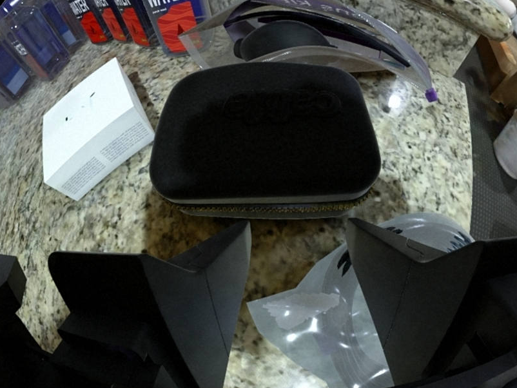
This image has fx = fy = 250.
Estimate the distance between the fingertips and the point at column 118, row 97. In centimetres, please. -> 17.7cm
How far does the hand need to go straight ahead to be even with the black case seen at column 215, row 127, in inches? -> 1.3in
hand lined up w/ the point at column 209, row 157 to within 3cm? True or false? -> false
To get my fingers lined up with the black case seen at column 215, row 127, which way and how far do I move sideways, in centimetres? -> left by 4.2cm
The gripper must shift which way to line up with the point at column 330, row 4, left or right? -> right
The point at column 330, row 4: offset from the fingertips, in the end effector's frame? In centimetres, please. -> right by 3.2cm, up by 15.1cm, forward by 10.6cm
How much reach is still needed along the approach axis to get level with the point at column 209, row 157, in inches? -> 0.9in
